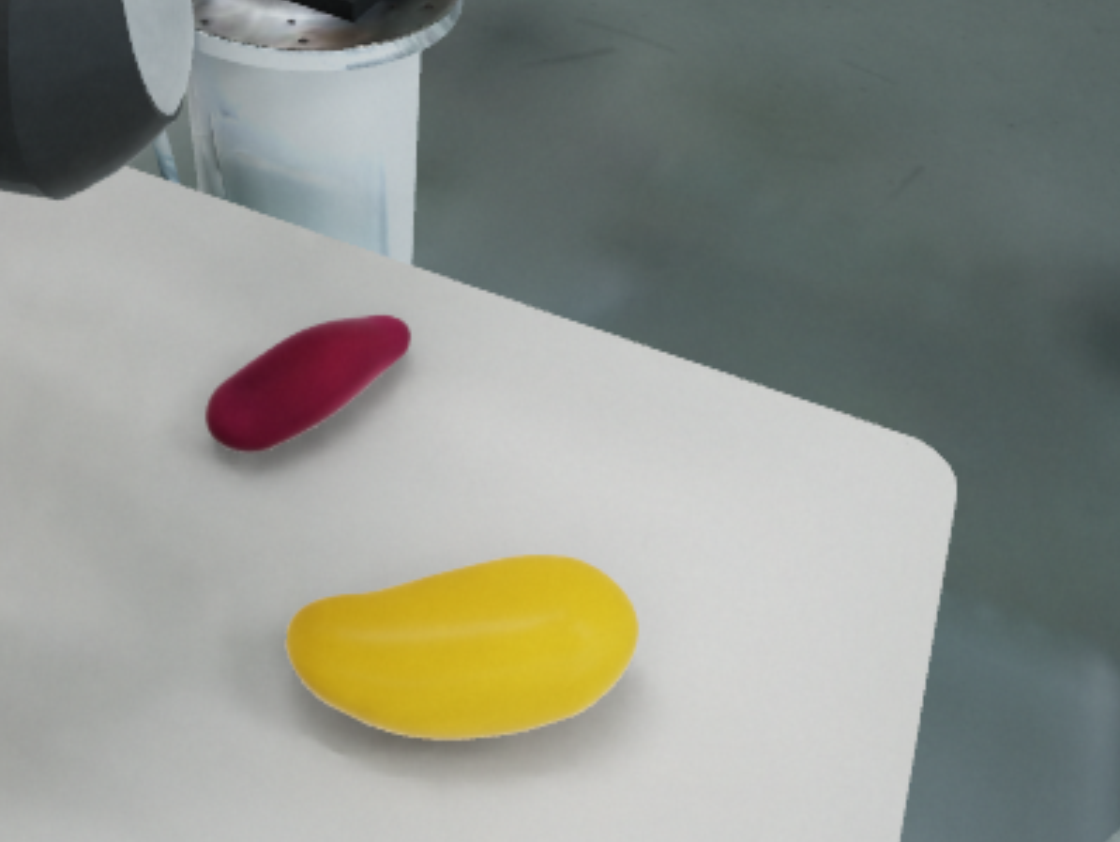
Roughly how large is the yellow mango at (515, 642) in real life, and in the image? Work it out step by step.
Actual size ≈ 12.3 cm
Edge pixels: (311, 689), (635, 616)
Apparent size = √((635 − 311)² + (689 − 616)²) = 332 px
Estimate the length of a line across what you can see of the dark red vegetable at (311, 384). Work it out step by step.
Actual size ≈ 4.1 cm
Edge pixels: (282, 341), (331, 414)
Apparent size = √((331 − 282)² + (414 − 341)²) = 88 px
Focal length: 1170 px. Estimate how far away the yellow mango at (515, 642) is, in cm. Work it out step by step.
Distance from the camera = focal length × actual size ÷ apparent size = 1170 × 12.3 ÷ 332 = 43.3 cm
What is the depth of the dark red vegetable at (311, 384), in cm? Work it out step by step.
Distance from the camera = focal length × actual size ÷ apparent size = 1170 × 4.1 ÷ 88 = 54.5 cm
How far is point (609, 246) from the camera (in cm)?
190.1
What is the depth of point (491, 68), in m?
2.222
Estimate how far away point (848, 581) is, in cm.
54.4
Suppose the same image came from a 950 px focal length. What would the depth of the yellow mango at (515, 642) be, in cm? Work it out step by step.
Distance from the camera = focal length × actual size ÷ apparent size = 950 × 12.3 ÷ 332 = 35.2 cm
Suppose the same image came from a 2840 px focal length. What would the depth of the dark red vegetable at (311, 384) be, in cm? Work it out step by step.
Distance from the camera = focal length × actual size ÷ apparent size = 2840 × 4.1 ÷ 88 = 132.3 cm
